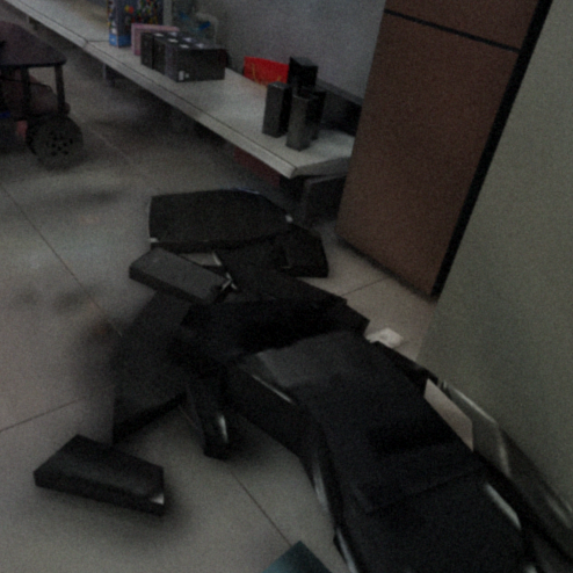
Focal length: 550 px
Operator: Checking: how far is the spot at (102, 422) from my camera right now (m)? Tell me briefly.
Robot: 0.851m.
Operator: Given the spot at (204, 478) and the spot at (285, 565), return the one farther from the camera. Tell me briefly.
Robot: the spot at (204, 478)
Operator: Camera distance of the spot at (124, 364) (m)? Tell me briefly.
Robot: Looks like 0.924m.
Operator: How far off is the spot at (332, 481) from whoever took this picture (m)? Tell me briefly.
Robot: Around 0.750m.
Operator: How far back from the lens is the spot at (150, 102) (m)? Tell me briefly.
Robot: Close to 2.102m.
